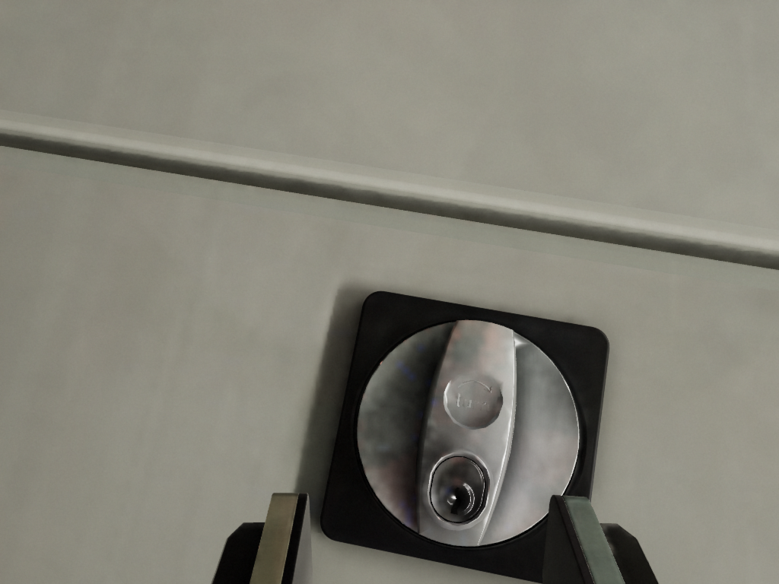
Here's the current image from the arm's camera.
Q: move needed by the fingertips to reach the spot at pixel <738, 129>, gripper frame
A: About 122 mm to the right, 55 mm up and 166 mm forward.
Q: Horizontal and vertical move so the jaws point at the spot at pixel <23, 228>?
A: Shift 145 mm to the left and 19 mm up.
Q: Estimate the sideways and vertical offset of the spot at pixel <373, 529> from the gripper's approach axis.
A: To center the spot at pixel <373, 529> on the tool axis, the gripper moves 12 mm to the left and 65 mm down.
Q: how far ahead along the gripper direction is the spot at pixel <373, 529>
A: 90 mm from the fingertips.
